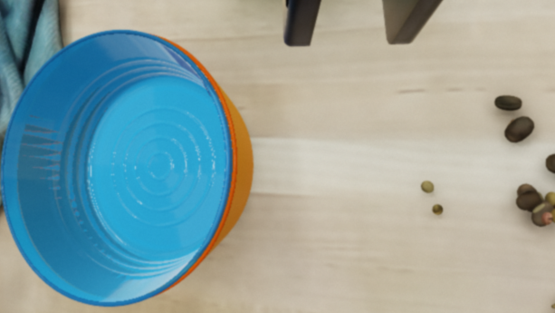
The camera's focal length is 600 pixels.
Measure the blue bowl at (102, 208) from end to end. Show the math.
Actual size: about 12.0 cm
Endpoints: (116, 29), (116, 306)
Size in the image = 306 - 29 = 277 px
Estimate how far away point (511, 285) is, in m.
0.242
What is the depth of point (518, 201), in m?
0.238
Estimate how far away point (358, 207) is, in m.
0.271
